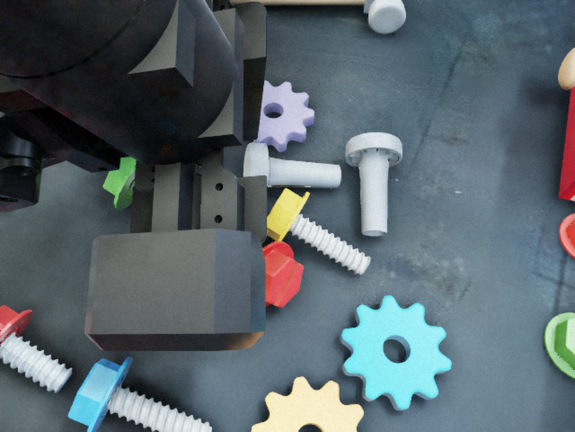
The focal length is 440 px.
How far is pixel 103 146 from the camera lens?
6.14 inches

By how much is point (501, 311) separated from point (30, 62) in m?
0.236

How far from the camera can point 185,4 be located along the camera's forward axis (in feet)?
0.381

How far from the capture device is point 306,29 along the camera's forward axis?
33.9 cm

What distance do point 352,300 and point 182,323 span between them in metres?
0.121

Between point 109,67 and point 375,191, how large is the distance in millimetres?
171

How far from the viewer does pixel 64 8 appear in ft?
0.290

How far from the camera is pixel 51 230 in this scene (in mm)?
258

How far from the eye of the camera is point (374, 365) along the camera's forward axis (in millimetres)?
214

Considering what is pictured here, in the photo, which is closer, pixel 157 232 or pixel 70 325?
pixel 157 232

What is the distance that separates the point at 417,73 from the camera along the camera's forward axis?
318 mm

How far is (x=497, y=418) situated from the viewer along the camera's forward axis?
0.212 meters

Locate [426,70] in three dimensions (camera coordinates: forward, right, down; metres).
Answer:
(0.319, 0.100, -0.104)

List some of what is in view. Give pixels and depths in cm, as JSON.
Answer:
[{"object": "blue headed bolt", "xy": [101, 387], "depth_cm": 18.9}, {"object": "blue gear", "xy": [376, 323], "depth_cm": 22.4}, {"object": "yellow headed bolt", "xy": [326, 243], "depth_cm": 23.7}, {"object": "nail", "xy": [285, 178], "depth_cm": 25.4}]

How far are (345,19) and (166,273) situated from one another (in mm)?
276

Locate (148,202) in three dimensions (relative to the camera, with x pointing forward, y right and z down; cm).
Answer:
(18.9, -5.9, -0.6)

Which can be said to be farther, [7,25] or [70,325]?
[70,325]

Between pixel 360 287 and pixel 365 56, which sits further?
pixel 365 56
